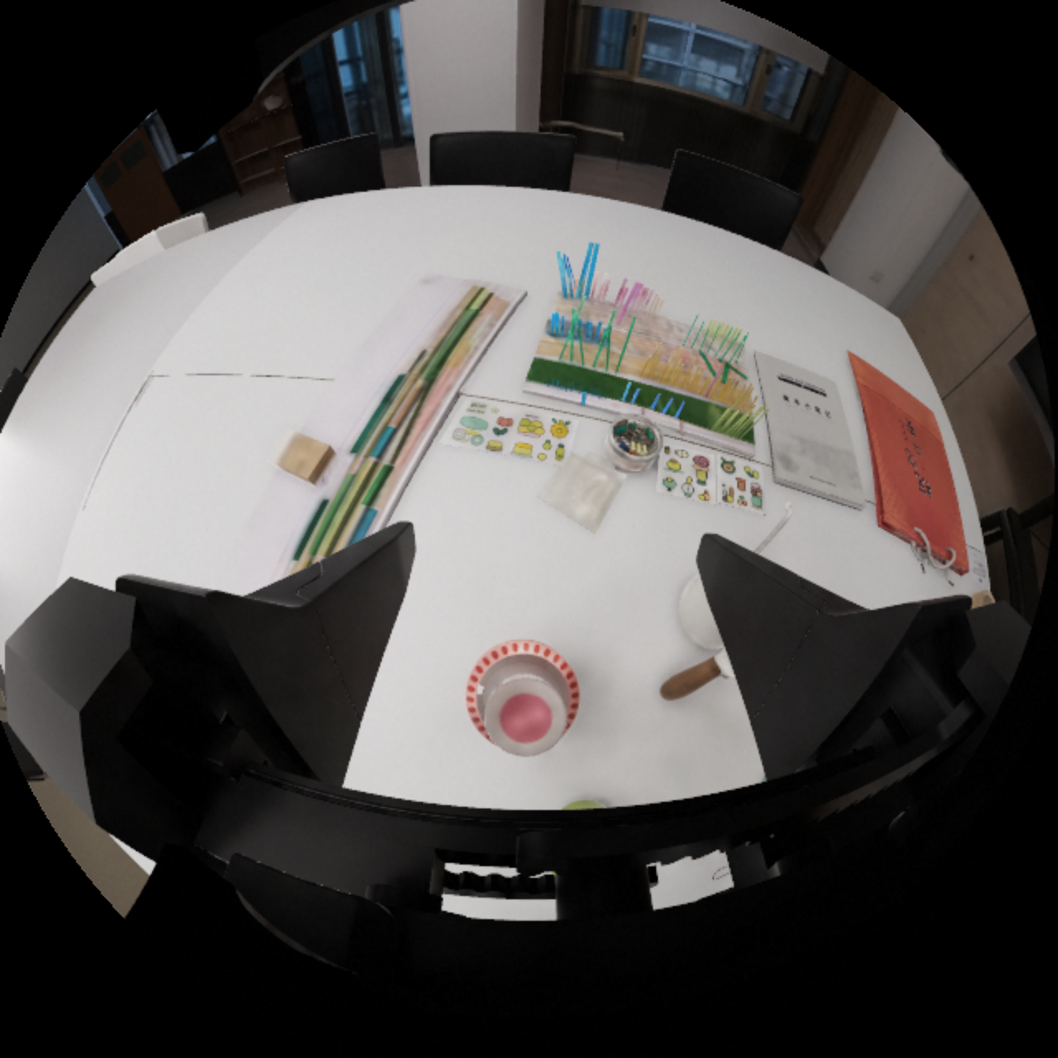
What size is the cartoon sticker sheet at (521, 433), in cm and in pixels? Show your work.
Physical size ≈ 14.2 cm
Endpoints: (451, 420), (571, 443)
Apparent size = √((571 − 451)² + (443 − 420)²) = 122 px
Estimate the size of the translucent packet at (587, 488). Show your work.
Physical size ≈ 6.8 cm
Endpoints: (558, 469), (611, 503)
Apparent size = √((611 − 558)² + (503 − 469)²) = 63 px
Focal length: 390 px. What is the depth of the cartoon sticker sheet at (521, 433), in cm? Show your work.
Depth = focal length × physical size / apparent size = 390 × 14.2 / 122 = 45.4 cm
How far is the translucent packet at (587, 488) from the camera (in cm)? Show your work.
Depth = focal length × physical size / apparent size = 390 × 6.8 / 63 = 42.1 cm
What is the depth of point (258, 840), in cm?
2.9
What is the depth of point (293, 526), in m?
0.386
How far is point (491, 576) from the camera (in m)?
0.376
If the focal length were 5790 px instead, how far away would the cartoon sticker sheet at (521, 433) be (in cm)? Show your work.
Depth = focal length × physical size / apparent size = 5790 × 14.2 / 122 = 673.9 cm
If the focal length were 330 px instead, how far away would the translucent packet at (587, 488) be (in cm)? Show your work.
Depth = focal length × physical size / apparent size = 330 × 6.8 / 63 = 35.6 cm
